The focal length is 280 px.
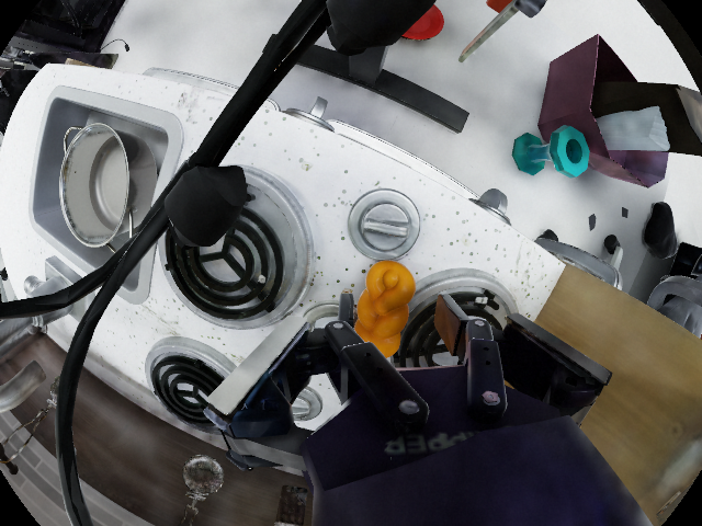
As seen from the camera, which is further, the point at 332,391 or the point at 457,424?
the point at 332,391

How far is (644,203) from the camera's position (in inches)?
29.01

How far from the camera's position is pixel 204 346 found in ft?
0.756

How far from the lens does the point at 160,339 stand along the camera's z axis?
23.3cm

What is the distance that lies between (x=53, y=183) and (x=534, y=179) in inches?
43.92

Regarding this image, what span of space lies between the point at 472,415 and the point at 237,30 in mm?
984

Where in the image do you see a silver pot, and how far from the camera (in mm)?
(110, 189), 248 mm

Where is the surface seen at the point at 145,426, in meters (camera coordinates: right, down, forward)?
(-0.263, 0.209, 0.247)

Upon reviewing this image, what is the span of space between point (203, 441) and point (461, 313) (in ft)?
1.163

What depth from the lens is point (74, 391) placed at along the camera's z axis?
0.037m

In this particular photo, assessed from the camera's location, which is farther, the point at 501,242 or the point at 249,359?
the point at 501,242

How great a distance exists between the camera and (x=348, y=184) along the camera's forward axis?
0.639ft

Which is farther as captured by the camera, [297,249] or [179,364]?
[179,364]

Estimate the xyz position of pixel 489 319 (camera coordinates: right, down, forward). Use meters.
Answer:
(0.114, 0.046, 0.207)

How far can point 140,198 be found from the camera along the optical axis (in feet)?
0.729

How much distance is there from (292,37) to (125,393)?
427 mm

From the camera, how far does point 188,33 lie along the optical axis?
1.890ft

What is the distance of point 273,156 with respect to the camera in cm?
18.8
